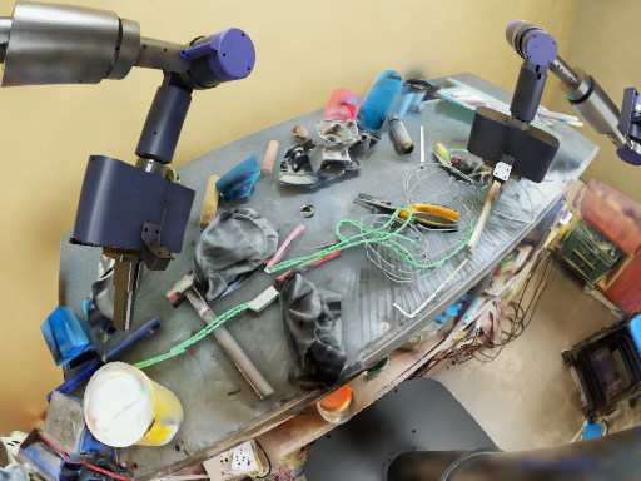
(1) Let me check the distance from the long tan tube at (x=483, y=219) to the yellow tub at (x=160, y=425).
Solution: 61.4 cm
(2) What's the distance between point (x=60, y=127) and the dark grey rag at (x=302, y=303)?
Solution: 69.1 cm
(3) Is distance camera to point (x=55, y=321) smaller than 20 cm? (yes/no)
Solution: no
